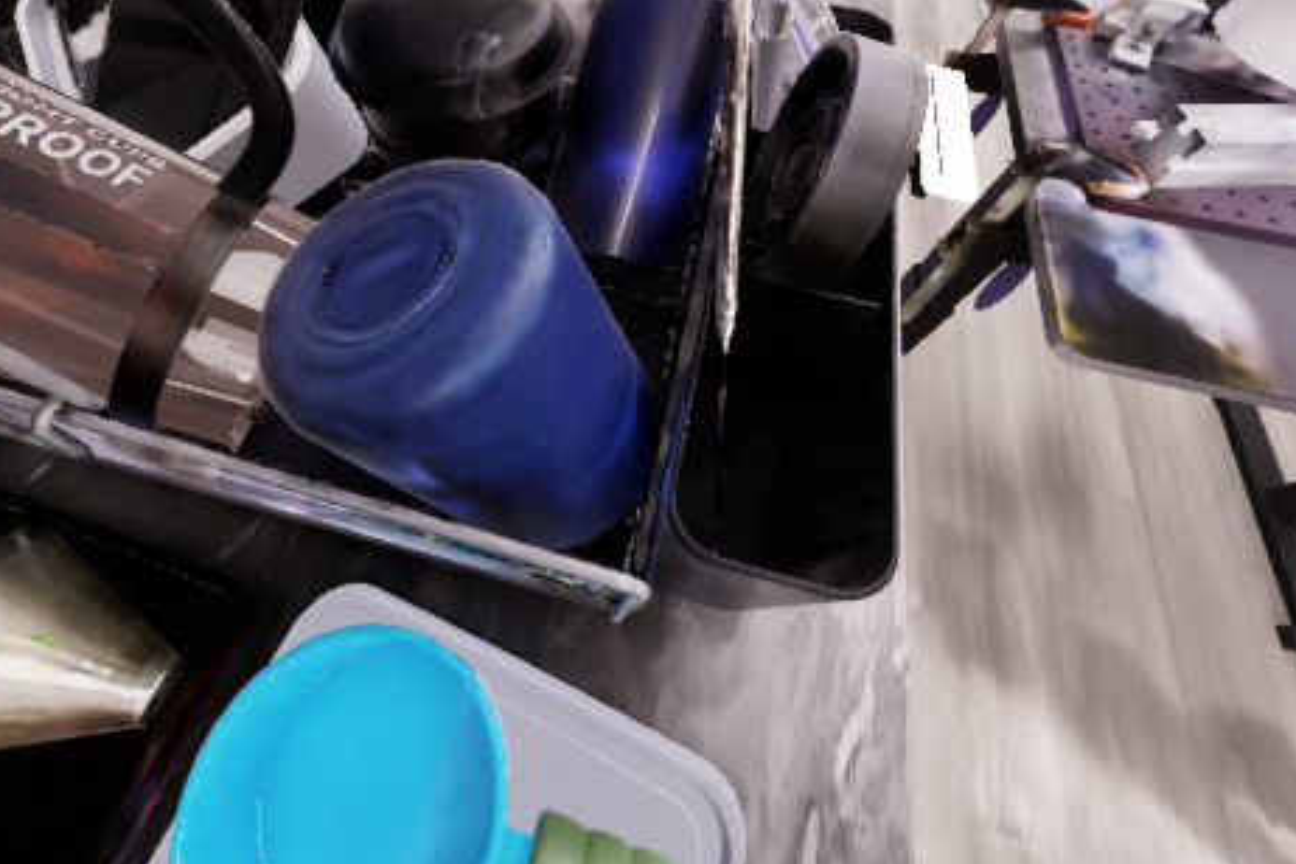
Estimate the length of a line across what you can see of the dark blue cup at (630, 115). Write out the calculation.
Actual span ≈ 6.4 cm
Endpoints: (569, 100), (712, 135)
Span in the image = √((712 − 569)² + (135 − 100)²) = 147 px
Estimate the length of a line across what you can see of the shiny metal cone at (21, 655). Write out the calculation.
Actual span ≈ 8.7 cm
Endpoints: (2, 524), (35, 743)
Span in the image = √((35 − 2)² + (743 − 524)²) = 221 px
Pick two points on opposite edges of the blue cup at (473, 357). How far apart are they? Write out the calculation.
Actual span ≈ 8.4 cm
Endpoints: (401, 490), (553, 210)
Span in the image = √((553 − 401)² + (490 − 210)²) = 319 px
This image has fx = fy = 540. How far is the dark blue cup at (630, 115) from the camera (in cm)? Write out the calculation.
Distance from the camera = focal length × actual span / span in the image = 540 × 6.4 / 147 = 23.5 cm
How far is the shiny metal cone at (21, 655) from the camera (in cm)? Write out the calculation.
Distance from the camera = focal length × actual span / span in the image = 540 × 8.7 / 221 = 21.3 cm
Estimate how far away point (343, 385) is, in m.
0.119
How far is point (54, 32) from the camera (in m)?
0.264
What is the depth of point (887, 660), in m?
0.267
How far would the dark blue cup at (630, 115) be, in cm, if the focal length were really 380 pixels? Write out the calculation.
Distance from the camera = focal length × actual span / span in the image = 380 × 6.4 / 147 = 16.5 cm
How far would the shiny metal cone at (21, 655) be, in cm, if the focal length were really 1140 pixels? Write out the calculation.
Distance from the camera = focal length × actual span / span in the image = 1140 × 8.7 / 221 = 44.9 cm
